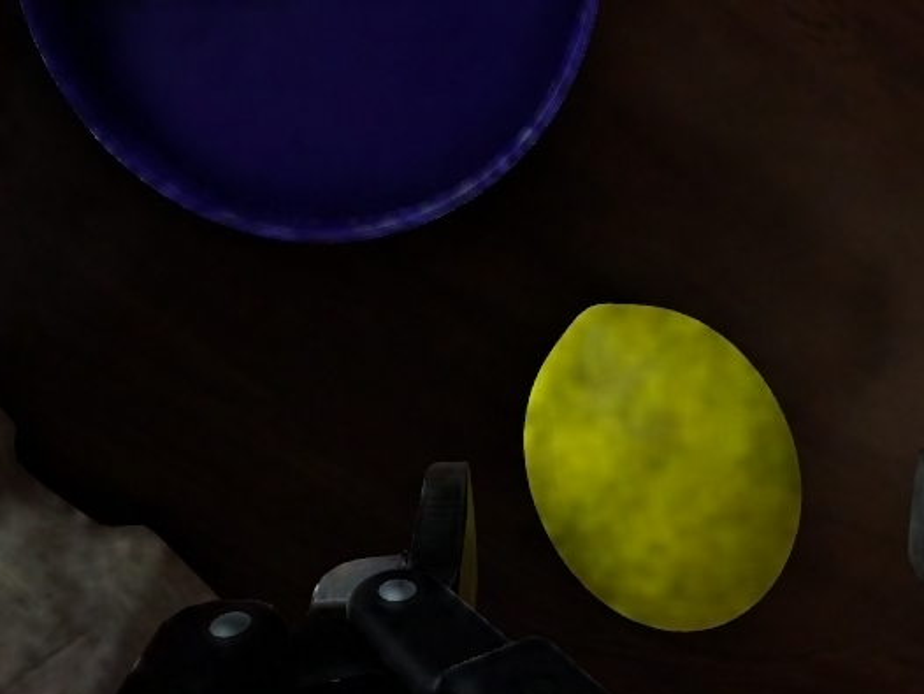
Horizontally, the spot at 483,167 is offset from the gripper to the left.
Depth aside, aligning with the spot at 828,285 needs a move of 1.2in to the right and 1.1in up.
The distance between the lens and the spot at 828,285 is 7.5in.
